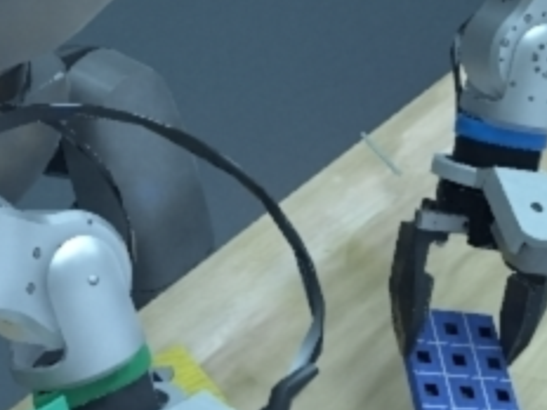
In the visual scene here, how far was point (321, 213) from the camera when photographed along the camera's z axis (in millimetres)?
899

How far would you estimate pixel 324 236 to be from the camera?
885 mm

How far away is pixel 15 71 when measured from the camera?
2.496 ft

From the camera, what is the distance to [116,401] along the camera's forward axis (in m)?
0.536

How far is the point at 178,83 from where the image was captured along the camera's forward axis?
194.9cm

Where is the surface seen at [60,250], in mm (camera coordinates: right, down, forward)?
(-86, 18, 512)

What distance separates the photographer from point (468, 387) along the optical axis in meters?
0.736

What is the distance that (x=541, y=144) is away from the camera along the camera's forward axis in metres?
0.710

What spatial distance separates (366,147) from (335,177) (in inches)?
1.83

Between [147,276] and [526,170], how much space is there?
1.053 feet

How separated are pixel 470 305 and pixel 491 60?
0.243 metres

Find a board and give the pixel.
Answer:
(463, 392)

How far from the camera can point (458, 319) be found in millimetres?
768

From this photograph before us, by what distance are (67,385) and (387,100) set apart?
1594 millimetres

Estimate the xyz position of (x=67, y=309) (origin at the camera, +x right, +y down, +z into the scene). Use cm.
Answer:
(-8.3, 4.2, 51.2)
